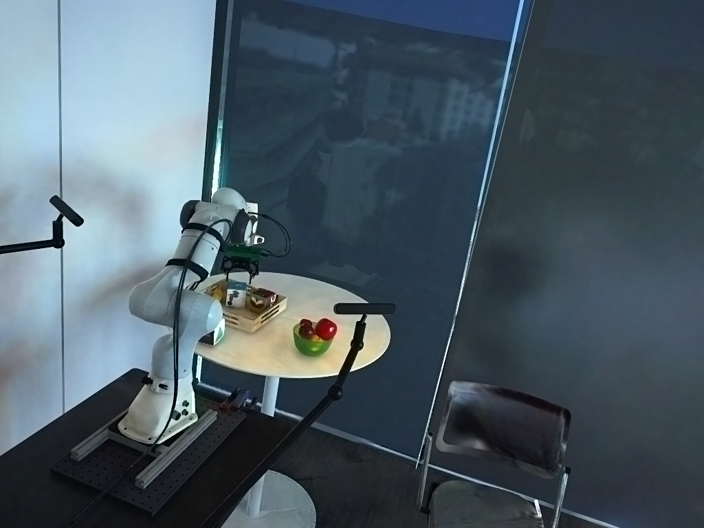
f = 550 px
<question>How far does the chair @ (493, 423) lie from the point of view of this shot?</question>
<answer>It's roughly 210 centimetres from the lens.</answer>
<question>camera to the patterned toy cube @ (235, 299) distance pls</question>
<answer>225 centimetres, roughly.</answer>
<question>Tell me how far into the scene the green bowl @ (300, 344) sits, measured from the camera.</question>
<answer>It's about 196 centimetres away.</answer>
